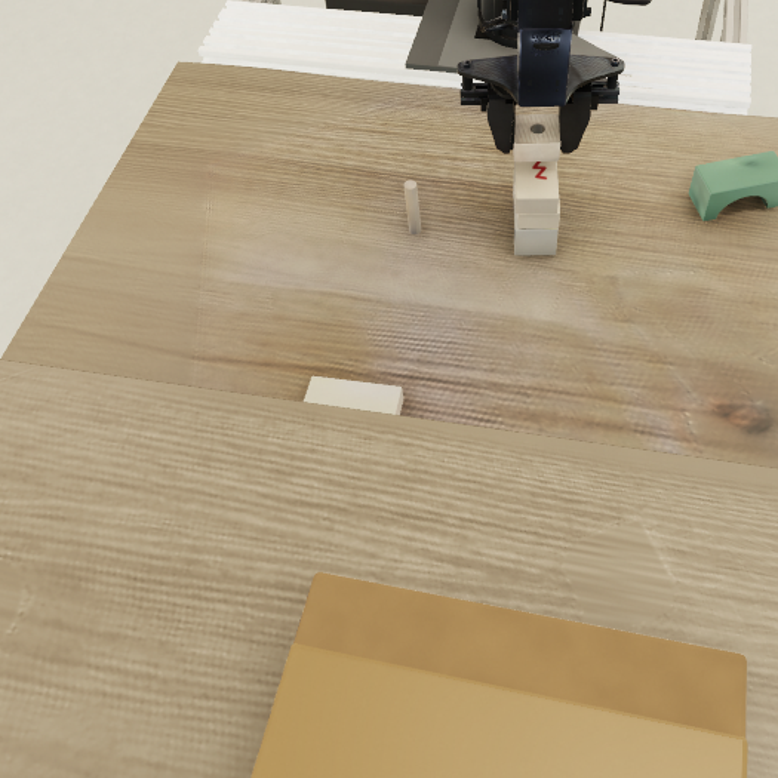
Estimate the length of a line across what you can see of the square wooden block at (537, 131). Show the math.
True size ≈ 3.3 cm
Edge pixels: (537, 114), (537, 161)
Apparent size = 161 - 114 = 47 px
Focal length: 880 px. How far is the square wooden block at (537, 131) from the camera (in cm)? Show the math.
Distance from the camera = focal length · true size / apparent size = 880 · 3.3 / 47 = 61.8 cm
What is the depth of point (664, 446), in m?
0.547
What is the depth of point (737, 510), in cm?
38.3
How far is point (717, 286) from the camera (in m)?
0.617
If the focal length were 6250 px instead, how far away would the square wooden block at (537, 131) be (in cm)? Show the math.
Distance from the camera = focal length · true size / apparent size = 6250 · 3.3 / 47 = 438.8 cm
